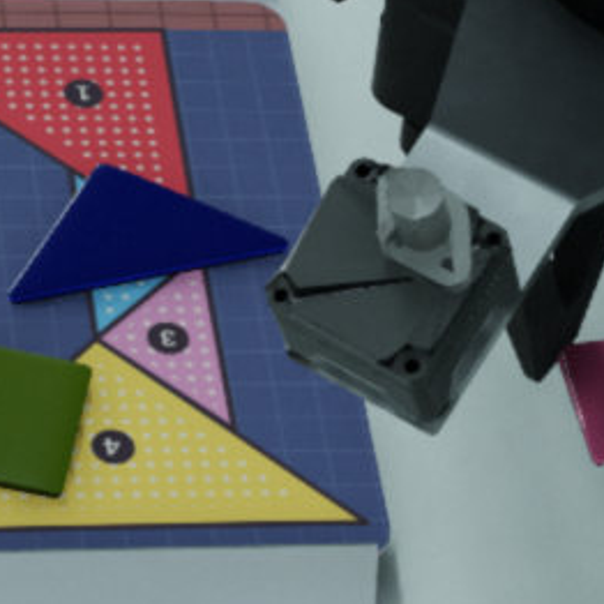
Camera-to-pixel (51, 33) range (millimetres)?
629 mm

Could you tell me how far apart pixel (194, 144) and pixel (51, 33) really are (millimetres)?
41 mm

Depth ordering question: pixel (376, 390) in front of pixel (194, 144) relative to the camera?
yep

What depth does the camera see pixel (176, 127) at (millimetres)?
616 mm

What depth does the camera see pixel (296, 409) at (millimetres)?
572 mm

